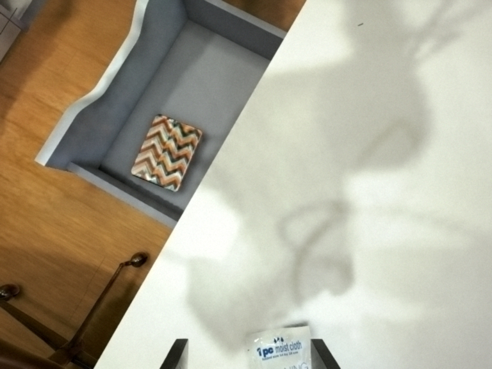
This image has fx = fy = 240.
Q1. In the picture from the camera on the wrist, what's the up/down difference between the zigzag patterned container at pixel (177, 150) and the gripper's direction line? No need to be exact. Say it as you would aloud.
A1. Seven inches up

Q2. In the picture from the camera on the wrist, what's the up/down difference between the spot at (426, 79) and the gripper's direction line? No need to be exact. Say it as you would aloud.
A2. Nine inches up

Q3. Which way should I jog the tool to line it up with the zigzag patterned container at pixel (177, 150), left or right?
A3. Left

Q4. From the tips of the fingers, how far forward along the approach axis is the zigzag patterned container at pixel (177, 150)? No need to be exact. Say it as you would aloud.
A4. Eight inches

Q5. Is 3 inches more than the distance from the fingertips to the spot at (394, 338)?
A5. No

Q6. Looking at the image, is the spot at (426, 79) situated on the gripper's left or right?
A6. Right

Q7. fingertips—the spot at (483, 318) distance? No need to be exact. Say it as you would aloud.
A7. Nine inches

